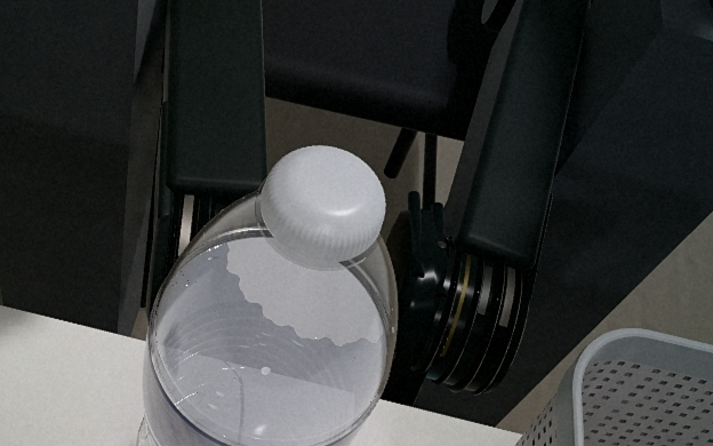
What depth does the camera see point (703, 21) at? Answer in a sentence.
Measured from the camera, point (703, 21) is 61.3cm away.

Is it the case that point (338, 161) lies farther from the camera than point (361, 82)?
No.

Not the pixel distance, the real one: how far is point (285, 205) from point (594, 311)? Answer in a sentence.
A string stretched from point (285, 205) to point (594, 311) would measure 76.8cm.

